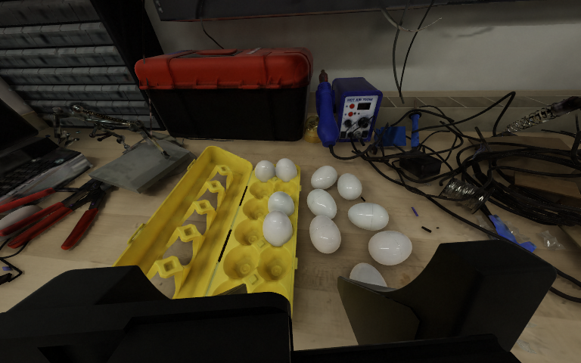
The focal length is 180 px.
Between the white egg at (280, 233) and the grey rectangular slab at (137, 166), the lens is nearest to the white egg.
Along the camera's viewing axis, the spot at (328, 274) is 0.253 meters out.
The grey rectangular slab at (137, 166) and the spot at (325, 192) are 0.425 meters apart.
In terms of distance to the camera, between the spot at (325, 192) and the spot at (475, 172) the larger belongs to the spot at (475, 172).
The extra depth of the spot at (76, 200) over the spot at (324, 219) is 0.115 meters.
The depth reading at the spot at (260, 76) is 0.426 meters.
